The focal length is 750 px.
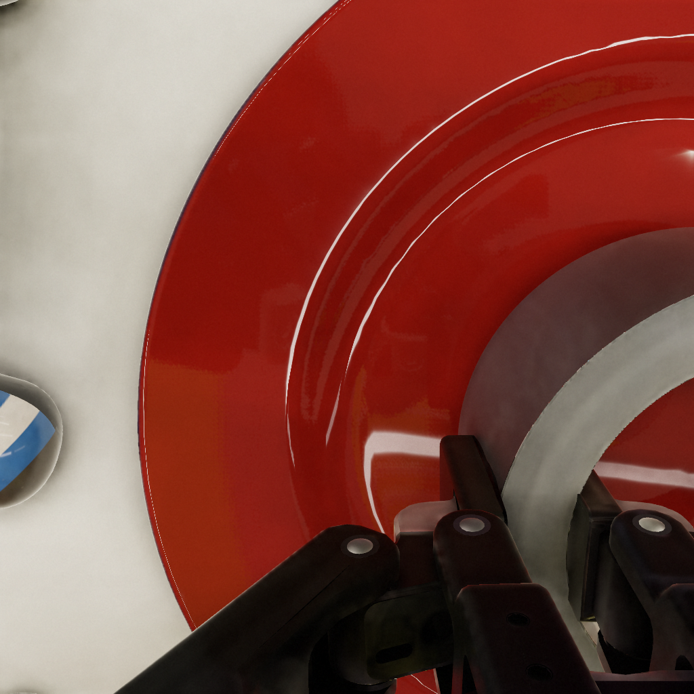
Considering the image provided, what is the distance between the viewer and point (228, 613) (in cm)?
9.7

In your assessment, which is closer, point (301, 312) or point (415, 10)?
point (415, 10)

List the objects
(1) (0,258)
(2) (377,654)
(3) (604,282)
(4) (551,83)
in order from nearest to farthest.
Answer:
1. (2) (377,654)
2. (3) (604,282)
3. (4) (551,83)
4. (1) (0,258)

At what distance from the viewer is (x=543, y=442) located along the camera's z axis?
0.429 feet

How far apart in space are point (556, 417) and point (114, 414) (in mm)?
125

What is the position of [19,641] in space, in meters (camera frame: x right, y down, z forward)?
(-0.098, 0.088, 0.223)

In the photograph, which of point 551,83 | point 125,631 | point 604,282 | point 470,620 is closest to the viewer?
point 470,620

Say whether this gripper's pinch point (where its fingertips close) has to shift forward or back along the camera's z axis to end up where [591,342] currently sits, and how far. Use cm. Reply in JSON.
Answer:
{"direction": "back", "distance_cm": 3.4}

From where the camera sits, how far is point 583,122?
18.0cm

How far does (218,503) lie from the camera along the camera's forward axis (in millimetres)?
190

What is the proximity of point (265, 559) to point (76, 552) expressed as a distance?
0.06 meters

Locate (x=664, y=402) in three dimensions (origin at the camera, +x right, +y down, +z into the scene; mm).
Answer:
(84, 15, 196)

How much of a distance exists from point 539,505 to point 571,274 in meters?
0.05

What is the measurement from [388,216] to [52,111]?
87 mm

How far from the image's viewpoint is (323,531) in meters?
0.12

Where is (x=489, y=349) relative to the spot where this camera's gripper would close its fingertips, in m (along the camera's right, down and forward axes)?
(-0.002, -0.028, 0.006)

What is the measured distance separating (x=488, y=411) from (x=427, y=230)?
5.5 centimetres

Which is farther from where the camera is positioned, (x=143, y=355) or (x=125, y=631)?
(x=125, y=631)

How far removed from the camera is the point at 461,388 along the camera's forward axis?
0.649 ft

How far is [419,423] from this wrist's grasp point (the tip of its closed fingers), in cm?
4.0

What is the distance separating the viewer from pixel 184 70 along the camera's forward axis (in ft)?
0.59

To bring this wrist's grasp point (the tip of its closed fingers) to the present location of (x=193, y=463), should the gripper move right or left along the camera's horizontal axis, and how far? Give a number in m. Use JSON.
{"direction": "left", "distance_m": 0.073}

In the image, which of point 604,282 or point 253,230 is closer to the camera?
point 604,282

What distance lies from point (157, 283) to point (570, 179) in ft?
0.34

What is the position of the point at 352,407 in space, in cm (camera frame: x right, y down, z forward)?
(0.2, 1.6, 20.1)

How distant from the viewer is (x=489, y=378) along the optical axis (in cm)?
16.2

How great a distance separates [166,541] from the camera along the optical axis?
18.8cm
